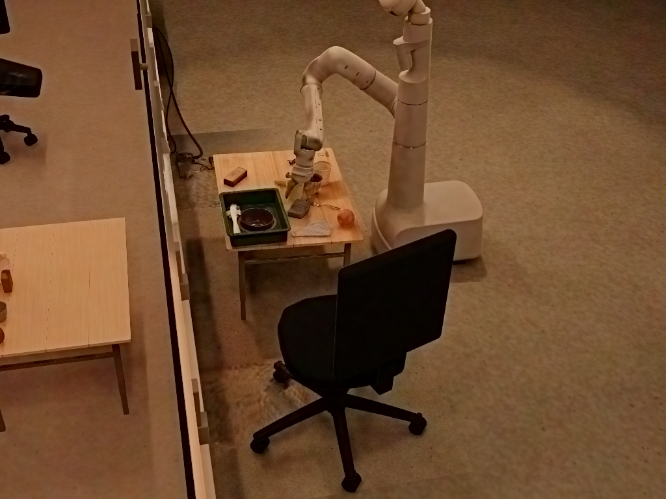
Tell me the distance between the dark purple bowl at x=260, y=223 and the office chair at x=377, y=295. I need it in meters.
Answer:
Around 1.16 metres, point to point.
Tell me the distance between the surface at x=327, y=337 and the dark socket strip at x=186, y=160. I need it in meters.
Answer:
Around 2.17 metres, point to point.
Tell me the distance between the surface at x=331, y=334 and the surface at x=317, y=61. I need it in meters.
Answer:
Around 1.32 metres, point to point.
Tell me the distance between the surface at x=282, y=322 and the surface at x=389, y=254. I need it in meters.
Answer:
Around 0.72 metres, point to point.
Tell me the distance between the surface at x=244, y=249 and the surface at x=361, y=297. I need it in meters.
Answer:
Around 1.09 metres, point to point.
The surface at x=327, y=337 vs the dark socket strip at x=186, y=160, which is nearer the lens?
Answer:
The closer one is the surface at x=327, y=337.
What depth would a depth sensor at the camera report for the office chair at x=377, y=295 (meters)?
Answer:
Roughly 2.54 metres from the viewpoint.
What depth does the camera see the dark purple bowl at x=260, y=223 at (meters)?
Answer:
I'd estimate 3.59 metres.
